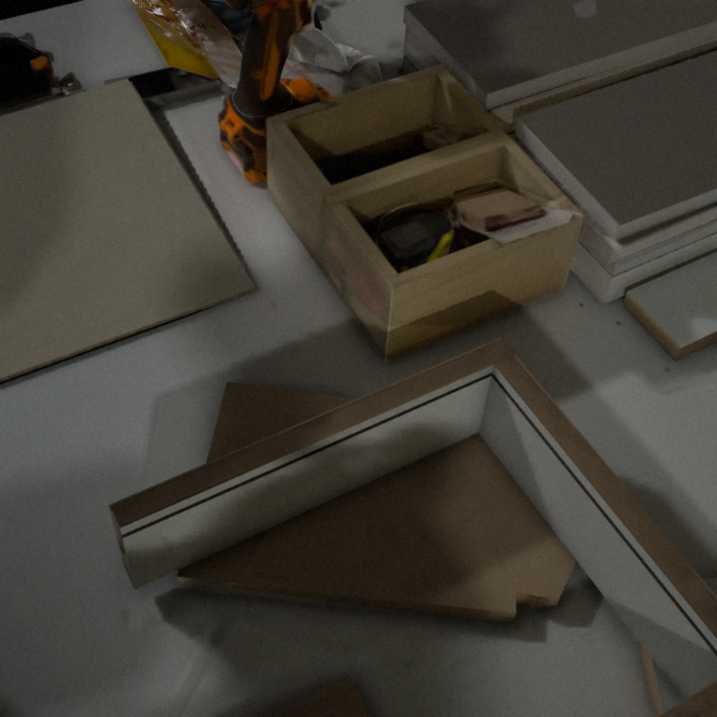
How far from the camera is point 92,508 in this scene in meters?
0.80

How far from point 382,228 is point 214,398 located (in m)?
0.19

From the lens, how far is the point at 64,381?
867mm

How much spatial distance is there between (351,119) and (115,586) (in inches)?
17.95

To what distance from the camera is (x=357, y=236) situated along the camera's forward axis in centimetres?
85.6

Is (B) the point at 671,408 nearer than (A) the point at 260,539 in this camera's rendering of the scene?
No

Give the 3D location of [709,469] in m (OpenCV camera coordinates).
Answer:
(0.267, 0.084, 0.841)

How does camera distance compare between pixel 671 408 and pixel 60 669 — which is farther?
pixel 671 408

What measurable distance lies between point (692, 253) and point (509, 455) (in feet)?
0.94

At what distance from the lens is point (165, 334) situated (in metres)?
0.90

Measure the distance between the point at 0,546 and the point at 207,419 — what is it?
0.579 ft

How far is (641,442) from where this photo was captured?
33.61 inches

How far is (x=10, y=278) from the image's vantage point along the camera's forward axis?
0.91m

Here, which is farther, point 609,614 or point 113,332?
point 113,332

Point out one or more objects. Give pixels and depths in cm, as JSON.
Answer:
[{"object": "grey panel", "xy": [642, 178], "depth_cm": 91.0}, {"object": "plywood board", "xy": [455, 523], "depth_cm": 78.1}]

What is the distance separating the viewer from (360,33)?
117.1cm

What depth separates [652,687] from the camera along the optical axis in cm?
72.3

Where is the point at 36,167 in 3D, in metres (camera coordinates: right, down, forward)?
(-0.286, -0.170, 0.982)
